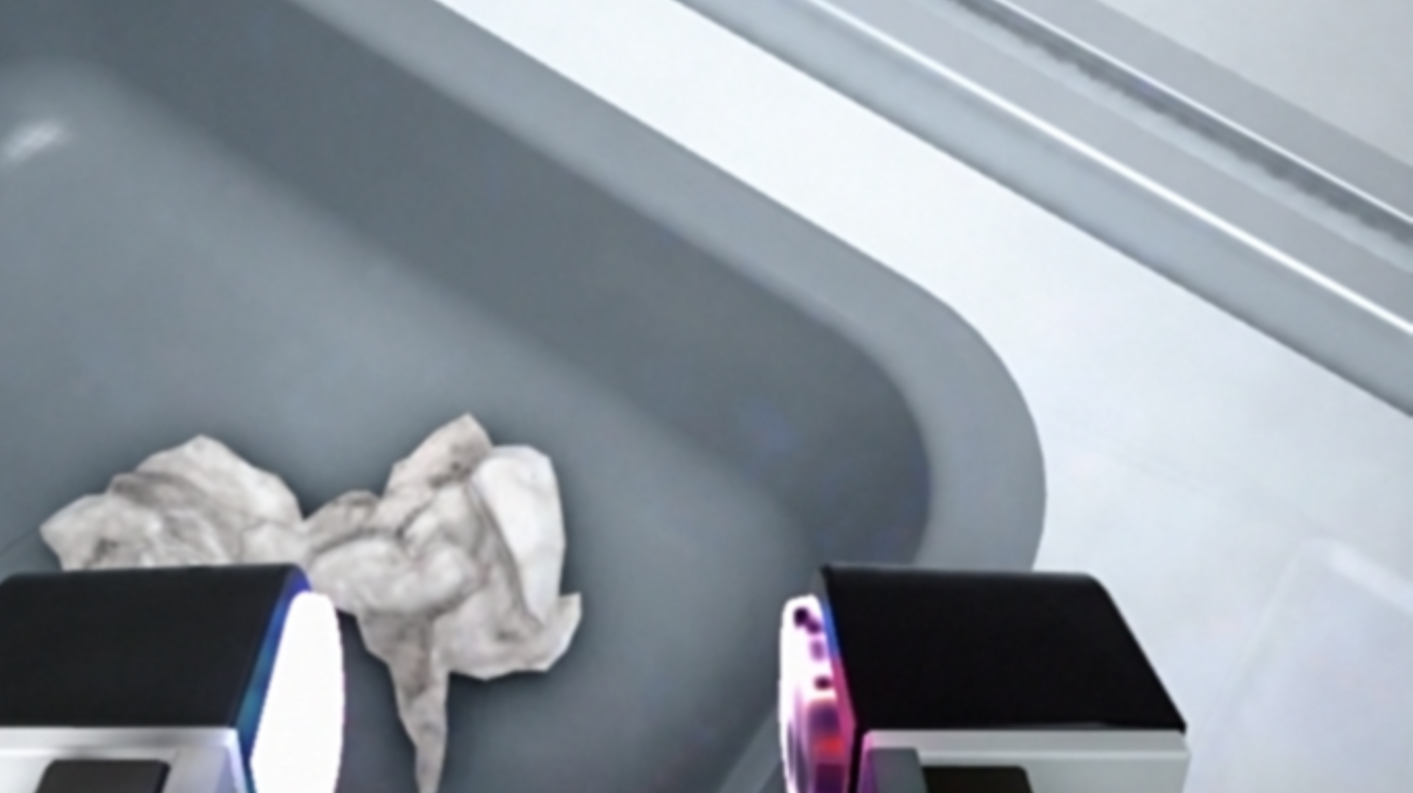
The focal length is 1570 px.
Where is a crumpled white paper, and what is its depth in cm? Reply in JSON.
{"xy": [470, 574], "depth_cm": 26.2}
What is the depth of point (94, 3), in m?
0.29
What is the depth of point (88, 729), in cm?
12.0
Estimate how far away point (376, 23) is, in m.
0.25
